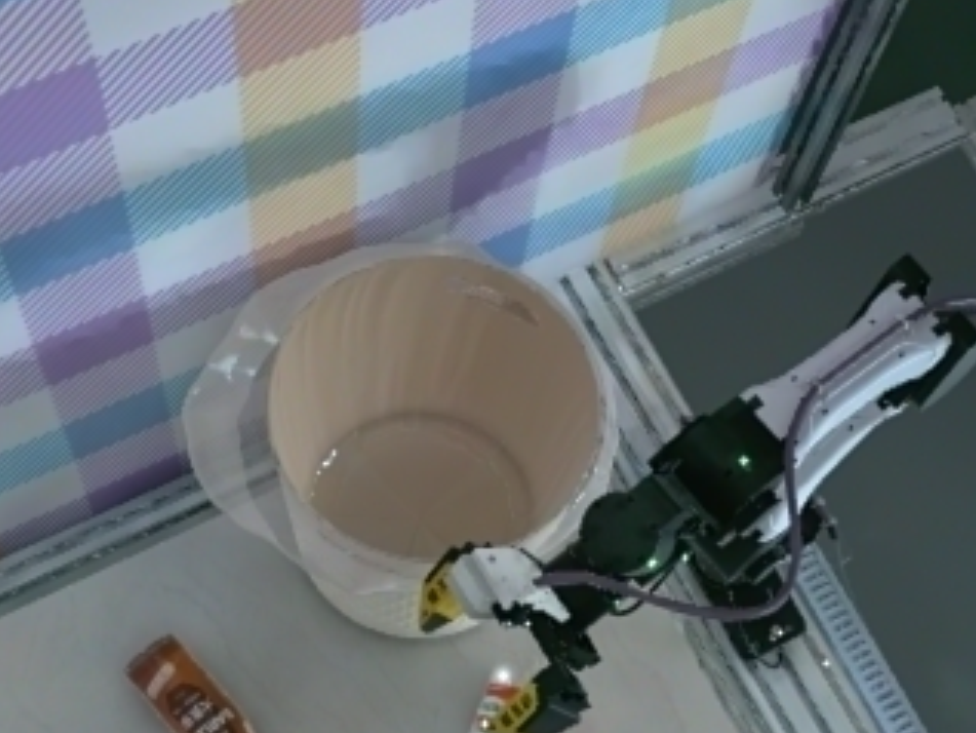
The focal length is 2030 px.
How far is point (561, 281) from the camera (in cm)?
197.8
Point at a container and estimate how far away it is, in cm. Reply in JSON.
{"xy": [358, 374], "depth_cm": 176.9}
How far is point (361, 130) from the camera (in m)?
1.471
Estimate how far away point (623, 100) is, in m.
1.671
